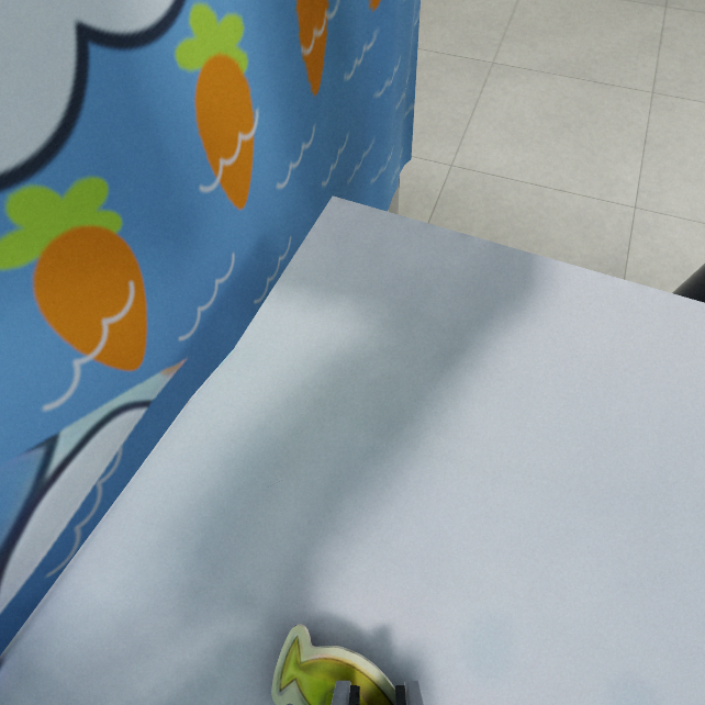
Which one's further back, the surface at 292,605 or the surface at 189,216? the surface at 189,216
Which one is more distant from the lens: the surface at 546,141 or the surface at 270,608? the surface at 546,141
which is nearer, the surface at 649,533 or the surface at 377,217 the surface at 649,533
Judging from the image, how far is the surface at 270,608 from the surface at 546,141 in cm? approximately 165.0 centimeters
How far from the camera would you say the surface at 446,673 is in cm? approximately 13.5 centimeters
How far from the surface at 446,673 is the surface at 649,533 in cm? approximately 10.7 centimeters
